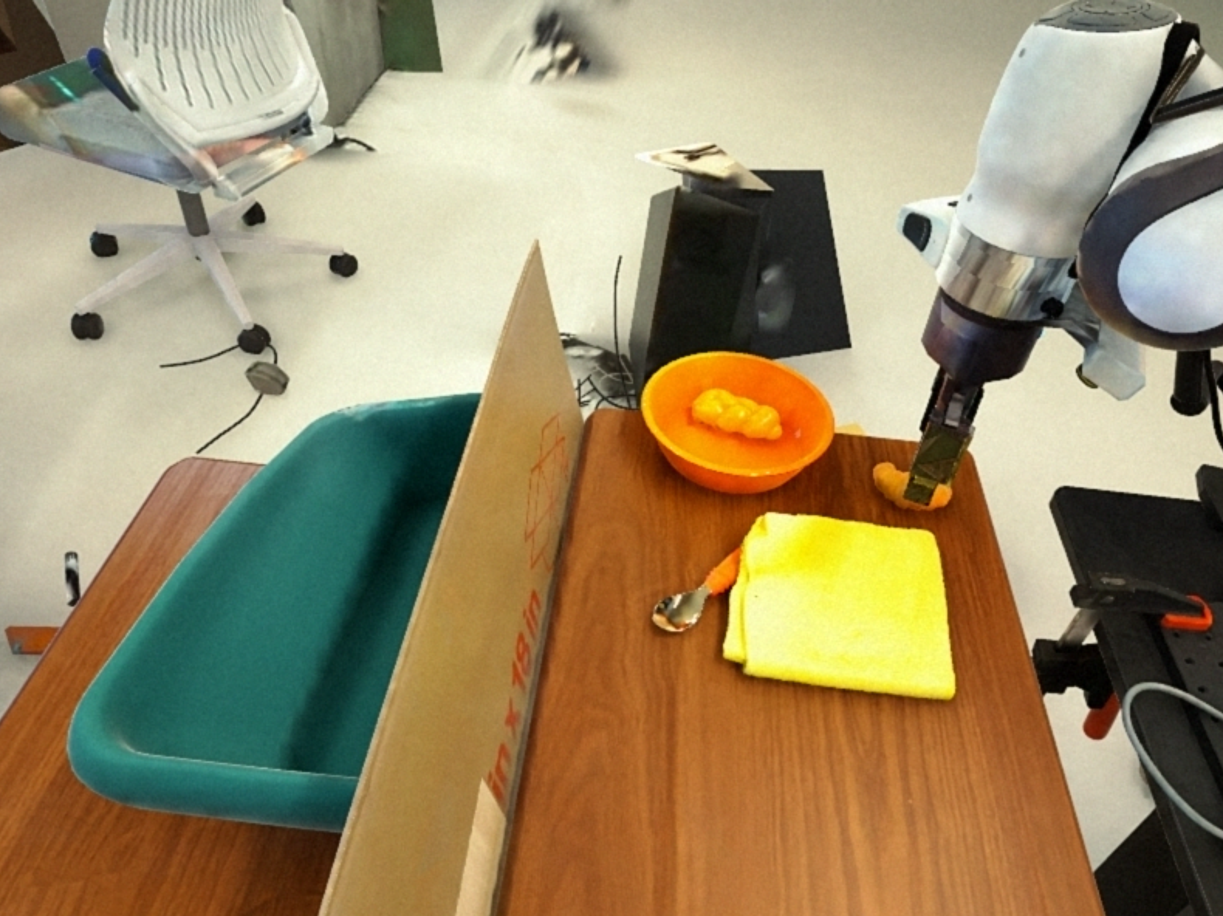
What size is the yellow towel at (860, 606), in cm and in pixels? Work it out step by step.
Actual size ≈ 15.5 cm
Endpoints: (732, 589), (947, 618)
Size in pixels = sqrt((947 - 732)^2 + (618 - 589)^2) = 217 px
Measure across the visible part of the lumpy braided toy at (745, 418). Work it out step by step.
Actual size ≈ 7.9 cm
Endpoints: (695, 400), (781, 432)
Size in pixels = sqrt((781 - 695)^2 + (432 - 400)^2) = 92 px
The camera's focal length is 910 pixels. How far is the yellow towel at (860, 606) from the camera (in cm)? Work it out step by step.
Depth = focal length * actual size / size in pixels = 910 * 15.5 / 217 = 65.0 cm
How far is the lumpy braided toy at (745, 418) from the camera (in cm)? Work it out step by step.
Depth = focal length * actual size / size in pixels = 910 * 7.9 / 92 = 78.1 cm
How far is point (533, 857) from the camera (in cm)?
51.7
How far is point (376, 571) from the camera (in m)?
0.806
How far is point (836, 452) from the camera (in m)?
0.796
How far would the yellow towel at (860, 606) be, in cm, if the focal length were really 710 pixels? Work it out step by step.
Depth = focal length * actual size / size in pixels = 710 * 15.5 / 217 = 50.7 cm
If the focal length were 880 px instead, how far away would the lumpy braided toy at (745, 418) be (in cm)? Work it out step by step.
Depth = focal length * actual size / size in pixels = 880 * 7.9 / 92 = 75.6 cm
